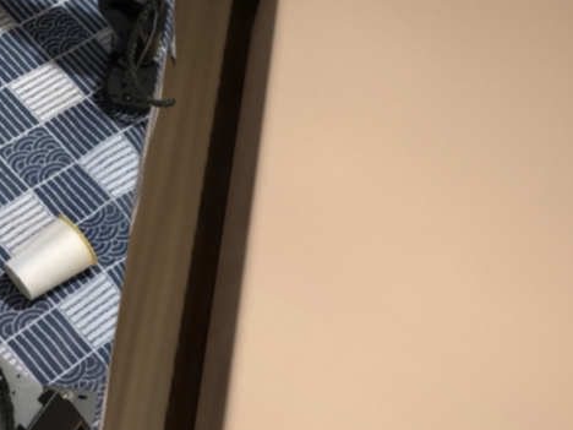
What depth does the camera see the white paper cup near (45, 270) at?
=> About 1.21 m from the camera.
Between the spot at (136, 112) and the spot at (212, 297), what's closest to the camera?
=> The spot at (136, 112), it seems.
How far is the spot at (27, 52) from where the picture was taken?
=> The spot at (27, 52) sits about 1.43 m away.
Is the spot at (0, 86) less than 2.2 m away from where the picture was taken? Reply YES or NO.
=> YES
